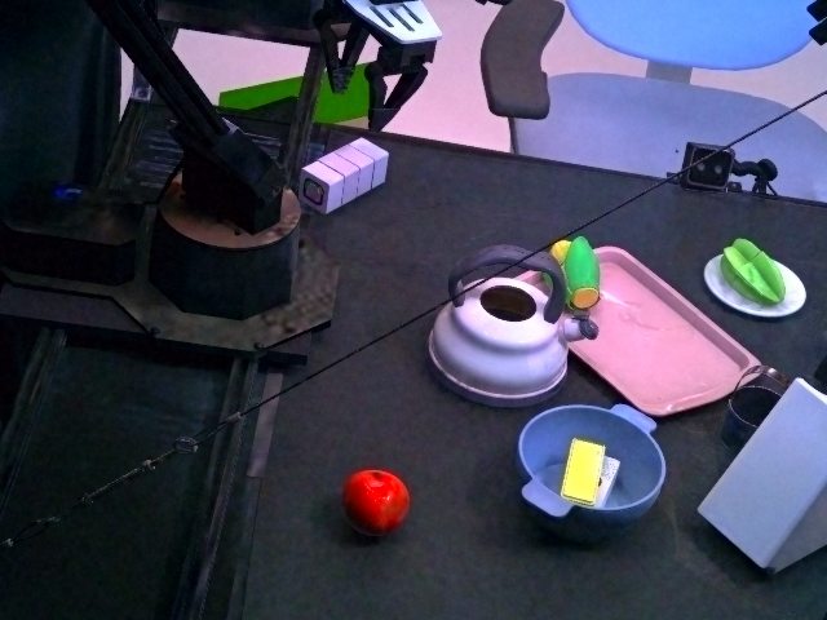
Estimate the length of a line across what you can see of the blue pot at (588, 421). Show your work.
Actual size: about 12.0 cm
Opposite edges: (518, 476), (665, 472)
Size in the image = sqrt((665 - 518)^2 + (476 - 472)^2) = 147 px
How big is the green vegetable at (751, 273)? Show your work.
Actual size: about 7.5 cm
Opposite edges: (726, 248), (780, 302)
Size in the image = sqrt((780 - 726)^2 + (302 - 248)^2) = 76 px
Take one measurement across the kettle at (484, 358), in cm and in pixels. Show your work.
Actual size: about 12.0 cm
Opposite edges: (439, 383), (560, 316)
Size in the image = sqrt((560 - 439)^2 + (383 - 316)^2) = 138 px
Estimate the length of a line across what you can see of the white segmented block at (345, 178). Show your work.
Actual size: about 5.0 cm
Opposite edges: (331, 152), (355, 196)
Size in the image = sqrt((355 - 331)^2 + (196 - 152)^2) = 50 px
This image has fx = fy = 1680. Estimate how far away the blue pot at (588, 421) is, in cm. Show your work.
Depth = focal length * actual size / size in the image = 1680 * 12.0 / 147 = 137.1 cm
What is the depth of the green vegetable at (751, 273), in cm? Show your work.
Depth = focal length * actual size / size in the image = 1680 * 7.5 / 76 = 165.8 cm
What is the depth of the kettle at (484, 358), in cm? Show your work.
Depth = focal length * actual size / size in the image = 1680 * 12.0 / 138 = 146.1 cm
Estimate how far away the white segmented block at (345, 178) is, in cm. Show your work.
Depth = focal length * actual size / size in the image = 1680 * 5.0 / 50 = 168.0 cm
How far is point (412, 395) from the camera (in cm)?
145.3
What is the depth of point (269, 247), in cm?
142.4
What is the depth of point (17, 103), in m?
1.476
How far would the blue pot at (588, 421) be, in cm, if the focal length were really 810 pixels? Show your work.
Depth = focal length * actual size / size in the image = 810 * 12.0 / 147 = 66.1 cm
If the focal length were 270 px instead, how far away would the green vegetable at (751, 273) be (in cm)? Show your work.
Depth = focal length * actual size / size in the image = 270 * 7.5 / 76 = 26.6 cm
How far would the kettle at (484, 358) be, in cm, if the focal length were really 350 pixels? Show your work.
Depth = focal length * actual size / size in the image = 350 * 12.0 / 138 = 30.4 cm
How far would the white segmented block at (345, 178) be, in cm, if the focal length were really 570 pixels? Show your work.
Depth = focal length * actual size / size in the image = 570 * 5.0 / 50 = 57.0 cm
